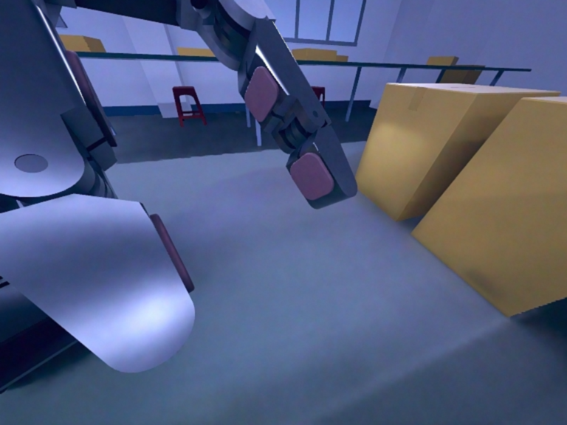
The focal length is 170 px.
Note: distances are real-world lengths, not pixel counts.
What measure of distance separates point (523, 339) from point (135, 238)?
3.667 ft

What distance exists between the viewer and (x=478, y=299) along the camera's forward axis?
2.229ft

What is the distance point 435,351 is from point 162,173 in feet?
6.234

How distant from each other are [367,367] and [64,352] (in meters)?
0.956

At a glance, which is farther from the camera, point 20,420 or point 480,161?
point 480,161

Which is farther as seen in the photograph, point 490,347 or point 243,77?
point 490,347

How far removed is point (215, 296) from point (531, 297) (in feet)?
3.674

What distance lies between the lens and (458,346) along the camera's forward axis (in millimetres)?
562

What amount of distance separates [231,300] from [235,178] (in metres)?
0.966

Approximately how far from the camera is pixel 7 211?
0.040m

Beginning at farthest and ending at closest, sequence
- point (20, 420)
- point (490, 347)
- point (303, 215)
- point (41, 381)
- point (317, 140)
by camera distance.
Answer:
1. point (303, 215)
2. point (490, 347)
3. point (41, 381)
4. point (20, 420)
5. point (317, 140)

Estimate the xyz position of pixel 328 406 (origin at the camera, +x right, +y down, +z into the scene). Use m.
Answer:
(0.122, 0.531, 0.456)

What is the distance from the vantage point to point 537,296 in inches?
21.79

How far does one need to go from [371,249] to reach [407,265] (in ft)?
0.540

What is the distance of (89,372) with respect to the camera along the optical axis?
1.624 feet

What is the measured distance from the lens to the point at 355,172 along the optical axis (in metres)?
1.487

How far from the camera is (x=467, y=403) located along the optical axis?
466mm

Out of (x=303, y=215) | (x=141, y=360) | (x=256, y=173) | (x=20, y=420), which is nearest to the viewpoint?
(x=141, y=360)

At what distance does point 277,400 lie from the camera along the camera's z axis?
0.462m

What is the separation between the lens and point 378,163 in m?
1.055

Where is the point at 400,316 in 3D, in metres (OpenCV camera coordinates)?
(0.440, 0.390, 0.627)

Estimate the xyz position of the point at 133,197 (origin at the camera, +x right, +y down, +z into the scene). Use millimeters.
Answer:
(-1025, -104, 1142)

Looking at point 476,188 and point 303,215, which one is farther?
point 303,215
